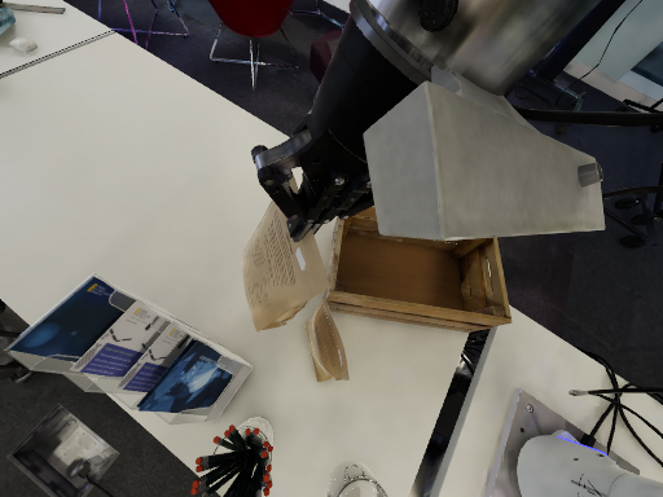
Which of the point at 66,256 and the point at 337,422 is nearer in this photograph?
the point at 337,422

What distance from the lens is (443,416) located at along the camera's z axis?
100.8 cm

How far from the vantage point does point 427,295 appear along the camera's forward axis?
62.1 cm

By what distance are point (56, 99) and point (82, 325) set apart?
2.766 ft

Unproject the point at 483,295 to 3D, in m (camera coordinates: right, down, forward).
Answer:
(0.336, 0.104, 0.554)

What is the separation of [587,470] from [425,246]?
1.555ft

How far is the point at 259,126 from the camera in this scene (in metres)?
0.798

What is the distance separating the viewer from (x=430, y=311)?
473 mm

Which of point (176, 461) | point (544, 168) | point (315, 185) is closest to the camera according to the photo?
point (544, 168)

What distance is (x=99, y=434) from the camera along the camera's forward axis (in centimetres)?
99.2

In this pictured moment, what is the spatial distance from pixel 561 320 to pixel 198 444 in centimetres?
186.8

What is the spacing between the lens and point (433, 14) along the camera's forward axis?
7.5 centimetres

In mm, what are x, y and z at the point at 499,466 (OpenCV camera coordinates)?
(313, 408, 469)

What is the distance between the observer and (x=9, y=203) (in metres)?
0.591

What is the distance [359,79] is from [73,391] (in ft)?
5.156

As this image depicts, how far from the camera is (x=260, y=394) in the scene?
495 millimetres

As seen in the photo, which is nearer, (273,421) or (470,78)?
(470,78)
